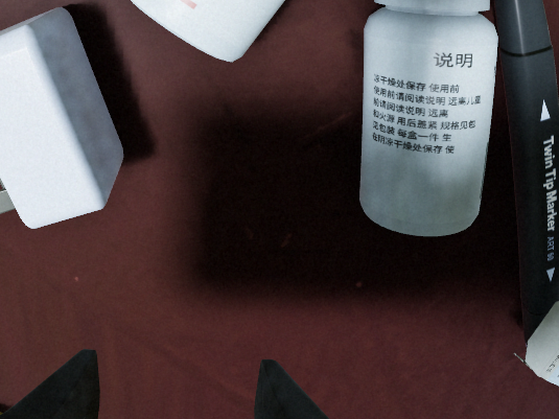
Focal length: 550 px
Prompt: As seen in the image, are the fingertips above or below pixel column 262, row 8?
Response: below

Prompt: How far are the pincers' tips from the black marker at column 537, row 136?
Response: roughly 4.7 inches

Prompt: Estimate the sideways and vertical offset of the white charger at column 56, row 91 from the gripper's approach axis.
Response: 1.0 inches left, 2.1 inches up

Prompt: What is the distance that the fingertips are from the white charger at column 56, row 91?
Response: roughly 2.7 inches

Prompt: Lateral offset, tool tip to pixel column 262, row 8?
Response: 0.7 inches right

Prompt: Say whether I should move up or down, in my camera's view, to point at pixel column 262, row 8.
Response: up

